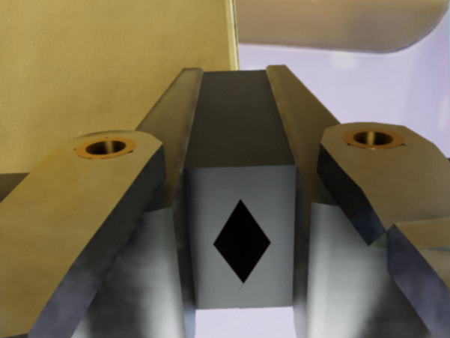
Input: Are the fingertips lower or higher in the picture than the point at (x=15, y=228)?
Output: higher
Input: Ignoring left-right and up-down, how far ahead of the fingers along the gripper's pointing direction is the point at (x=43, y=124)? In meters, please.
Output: 0.120 meters
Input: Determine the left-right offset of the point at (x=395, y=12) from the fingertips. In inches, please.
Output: right: 6.0 inches
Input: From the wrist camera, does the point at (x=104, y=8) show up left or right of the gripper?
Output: left
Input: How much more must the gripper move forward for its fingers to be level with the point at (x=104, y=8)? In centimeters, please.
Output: 16.7 centimeters
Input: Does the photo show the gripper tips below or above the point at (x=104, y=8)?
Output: below
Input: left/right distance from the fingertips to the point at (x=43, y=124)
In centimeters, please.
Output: left: 9.1 centimeters
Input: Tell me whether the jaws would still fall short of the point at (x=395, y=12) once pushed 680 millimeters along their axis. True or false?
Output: false
